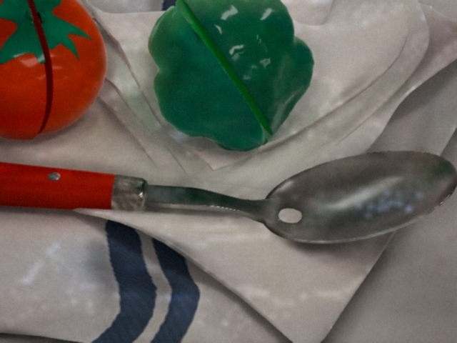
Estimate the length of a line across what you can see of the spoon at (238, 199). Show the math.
Physical size ~ 13.9 cm
Edges: (16, 206), (451, 194)
Size in pixels = sqrt((451 - 16)**2 + (206 - 194)**2) = 435 px
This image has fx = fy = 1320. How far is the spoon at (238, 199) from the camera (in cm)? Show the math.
Depth = focal length * physical size / size in pixels = 1320 * 13.9 / 435 = 42.2 cm
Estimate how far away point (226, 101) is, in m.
0.42
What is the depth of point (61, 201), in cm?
42.3
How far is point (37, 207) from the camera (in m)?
0.43
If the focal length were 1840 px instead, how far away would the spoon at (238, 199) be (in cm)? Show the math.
Depth = focal length * physical size / size in pixels = 1840 * 13.9 / 435 = 58.8 cm
